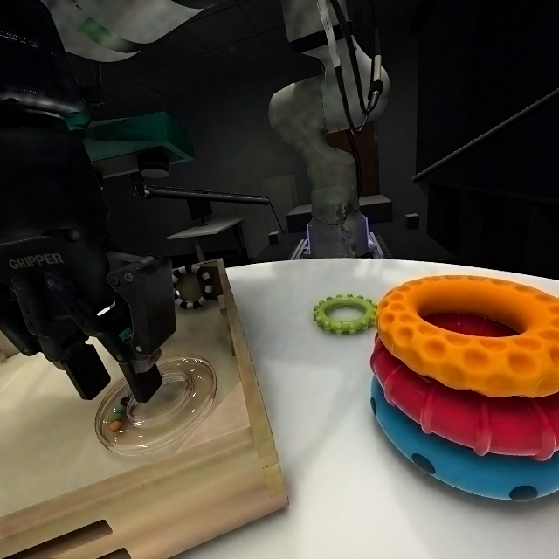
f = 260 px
[INFO] the spot at pixel (16,285) range from camera: 153mm.
[INFO] the clear ring seen at (127,435) distance from the light green ring seen at (339,327): 181mm.
[INFO] far object the spot at pixel (234,279) vs the light green ring seen at (339,327): The spot at pixel (234,279).
